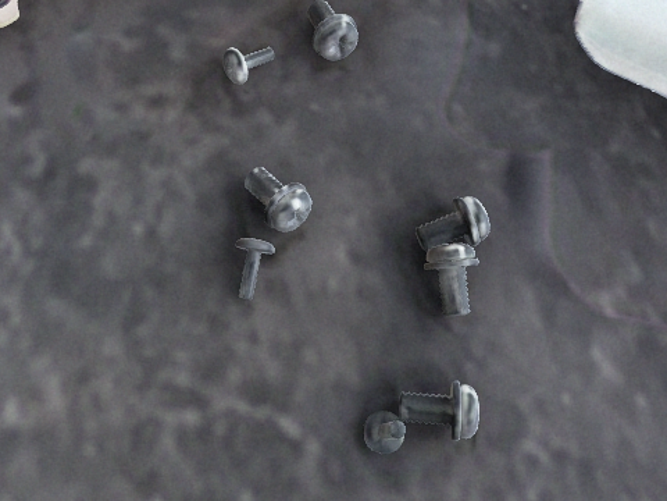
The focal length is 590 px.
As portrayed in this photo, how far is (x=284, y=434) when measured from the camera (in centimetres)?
11.4

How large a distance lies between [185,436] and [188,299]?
2.6 cm

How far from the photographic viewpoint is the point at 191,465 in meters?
0.109

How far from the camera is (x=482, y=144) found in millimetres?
142

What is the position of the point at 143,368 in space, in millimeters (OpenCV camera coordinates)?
(-37, 23, 114)

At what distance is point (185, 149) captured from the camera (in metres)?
0.130

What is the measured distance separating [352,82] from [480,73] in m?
0.033

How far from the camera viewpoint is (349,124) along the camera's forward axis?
138 millimetres

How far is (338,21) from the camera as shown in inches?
5.29

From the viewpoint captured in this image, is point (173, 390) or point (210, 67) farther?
point (210, 67)

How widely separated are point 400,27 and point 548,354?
0.086 metres

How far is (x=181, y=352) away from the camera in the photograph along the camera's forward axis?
0.116m

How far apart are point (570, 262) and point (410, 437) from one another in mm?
54

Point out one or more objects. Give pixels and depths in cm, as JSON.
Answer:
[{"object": "small silver screw", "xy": [285, 199], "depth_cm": 11.8}]

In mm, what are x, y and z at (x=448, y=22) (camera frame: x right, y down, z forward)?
(29, -58, 152)

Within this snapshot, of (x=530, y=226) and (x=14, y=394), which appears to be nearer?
(x=14, y=394)

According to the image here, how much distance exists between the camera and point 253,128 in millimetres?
134
